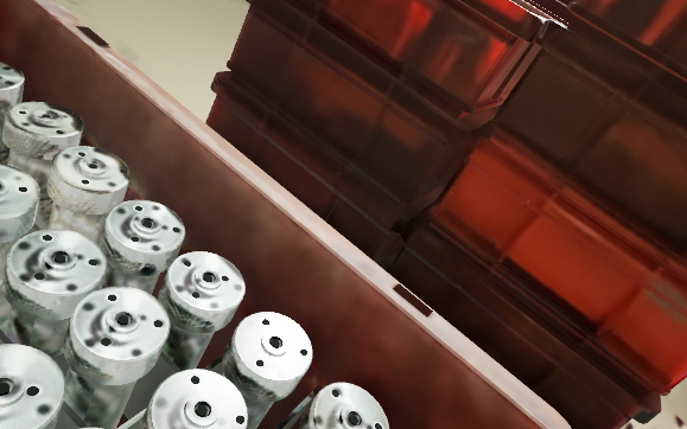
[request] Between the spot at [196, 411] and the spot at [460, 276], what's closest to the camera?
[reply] The spot at [196, 411].
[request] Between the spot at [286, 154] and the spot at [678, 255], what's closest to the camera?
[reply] The spot at [678, 255].
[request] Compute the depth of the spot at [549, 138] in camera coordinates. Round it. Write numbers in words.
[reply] Fifty-one centimetres.
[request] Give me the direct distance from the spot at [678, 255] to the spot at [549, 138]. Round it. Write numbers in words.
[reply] Sixteen centimetres.
